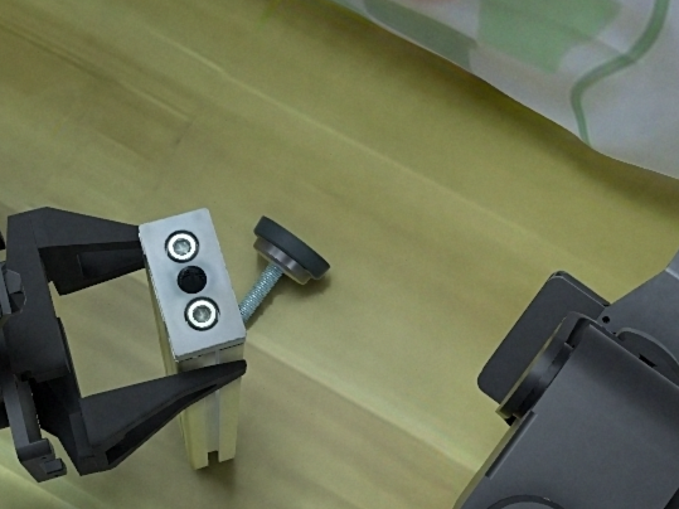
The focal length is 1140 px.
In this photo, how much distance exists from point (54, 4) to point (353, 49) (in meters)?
0.236

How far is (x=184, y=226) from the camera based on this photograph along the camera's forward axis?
0.480 m

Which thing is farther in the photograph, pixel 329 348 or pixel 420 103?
pixel 420 103

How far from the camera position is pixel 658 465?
42.0 centimetres

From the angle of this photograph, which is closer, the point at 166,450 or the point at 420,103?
the point at 166,450

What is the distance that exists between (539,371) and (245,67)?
0.498 m

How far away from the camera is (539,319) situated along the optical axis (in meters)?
0.535

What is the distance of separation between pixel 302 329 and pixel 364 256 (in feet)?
0.233

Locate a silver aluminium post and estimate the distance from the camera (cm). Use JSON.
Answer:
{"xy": [213, 326], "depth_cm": 46.8}

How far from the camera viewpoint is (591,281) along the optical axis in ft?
2.734

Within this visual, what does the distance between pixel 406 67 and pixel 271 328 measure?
0.770 ft

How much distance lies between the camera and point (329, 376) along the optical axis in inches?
31.24

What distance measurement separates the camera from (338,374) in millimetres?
794

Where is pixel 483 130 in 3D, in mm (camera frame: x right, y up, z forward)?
(109, 94, 870)

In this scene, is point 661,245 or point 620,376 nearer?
point 620,376

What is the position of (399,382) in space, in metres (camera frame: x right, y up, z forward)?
(0.042, -0.088, 0.796)

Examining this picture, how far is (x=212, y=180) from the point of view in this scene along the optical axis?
0.838 metres

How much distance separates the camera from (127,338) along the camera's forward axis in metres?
0.792
